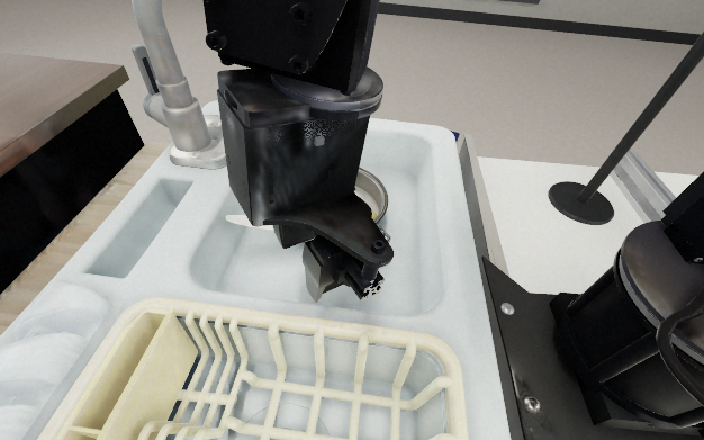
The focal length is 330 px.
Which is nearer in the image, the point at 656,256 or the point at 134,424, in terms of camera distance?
the point at 134,424

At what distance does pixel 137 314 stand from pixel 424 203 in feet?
0.766

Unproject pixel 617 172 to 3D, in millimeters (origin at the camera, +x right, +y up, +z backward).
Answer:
(364, 65, -443)

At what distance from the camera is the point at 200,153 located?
27.8 cm

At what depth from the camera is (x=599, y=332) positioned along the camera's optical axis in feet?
0.657

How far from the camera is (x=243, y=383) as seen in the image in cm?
21.1

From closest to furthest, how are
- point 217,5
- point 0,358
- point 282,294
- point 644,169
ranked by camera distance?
point 217,5 < point 0,358 < point 282,294 < point 644,169

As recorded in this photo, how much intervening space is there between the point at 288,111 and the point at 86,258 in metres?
0.196

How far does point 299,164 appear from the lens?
0.115 meters

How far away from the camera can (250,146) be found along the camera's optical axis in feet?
0.328

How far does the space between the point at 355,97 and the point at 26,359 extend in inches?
7.43

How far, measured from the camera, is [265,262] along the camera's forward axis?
283 millimetres

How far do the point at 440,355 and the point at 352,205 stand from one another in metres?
0.098

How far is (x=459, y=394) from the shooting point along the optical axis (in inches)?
6.29

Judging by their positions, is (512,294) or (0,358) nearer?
(0,358)

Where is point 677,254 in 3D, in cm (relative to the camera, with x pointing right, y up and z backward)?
(18.3, -2.0, -18.2)

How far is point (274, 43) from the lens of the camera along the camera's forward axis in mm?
90
